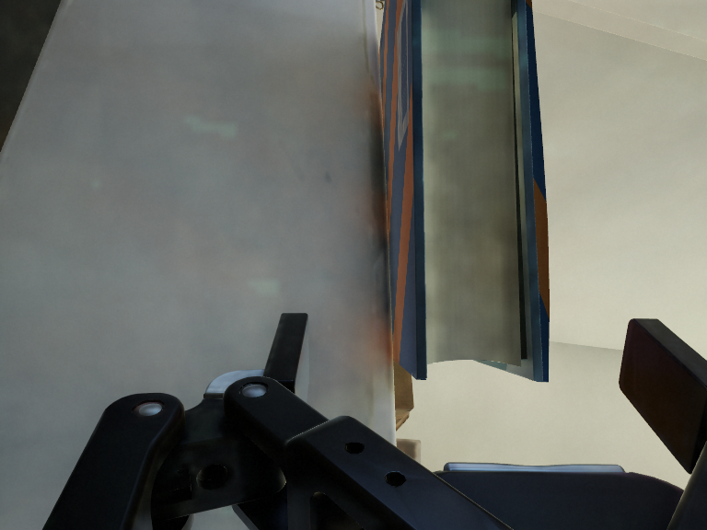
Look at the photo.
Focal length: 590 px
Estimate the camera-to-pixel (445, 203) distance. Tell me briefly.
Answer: Looks like 152 millimeters.
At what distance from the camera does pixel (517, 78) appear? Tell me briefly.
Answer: About 154 millimeters from the camera.
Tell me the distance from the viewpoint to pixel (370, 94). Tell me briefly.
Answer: 271 millimeters from the camera.
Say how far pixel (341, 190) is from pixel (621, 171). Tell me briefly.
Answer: I get 501 millimeters.
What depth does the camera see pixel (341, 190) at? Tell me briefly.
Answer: About 237 millimeters from the camera.
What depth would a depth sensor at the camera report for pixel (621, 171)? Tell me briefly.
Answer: 635 millimeters or so.
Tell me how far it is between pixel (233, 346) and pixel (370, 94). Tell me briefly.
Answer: They're about 140 millimeters apart.
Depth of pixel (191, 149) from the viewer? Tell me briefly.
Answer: Roughly 227 millimeters from the viewpoint.
